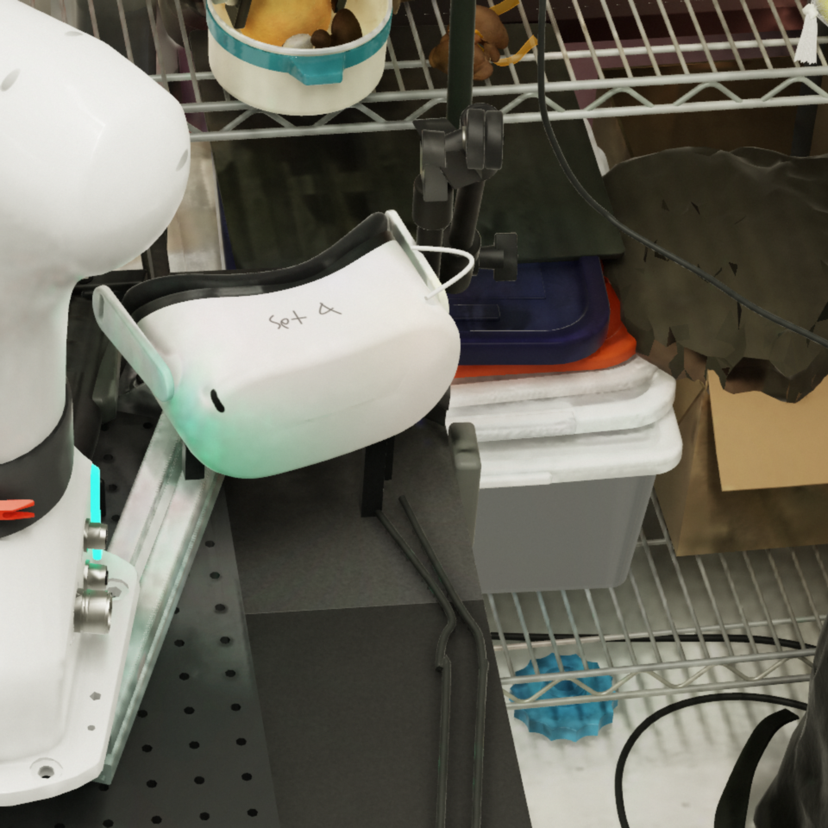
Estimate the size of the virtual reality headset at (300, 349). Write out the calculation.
Real size ~ 17.0 cm
Endpoints: (151, 390), (449, 310)
Size in the image = sqrt((449 - 151)**2 + (390 - 310)**2) = 309 px
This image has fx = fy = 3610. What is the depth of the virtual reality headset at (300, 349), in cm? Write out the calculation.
Distance = focal length * real size / size in the image = 3610 * 17.0 / 309 = 198.6 cm
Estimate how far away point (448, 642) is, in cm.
203.5
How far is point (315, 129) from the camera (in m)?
2.461
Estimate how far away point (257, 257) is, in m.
2.872
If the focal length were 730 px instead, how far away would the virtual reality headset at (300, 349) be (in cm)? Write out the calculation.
Distance = focal length * real size / size in the image = 730 * 17.0 / 309 = 40.2 cm
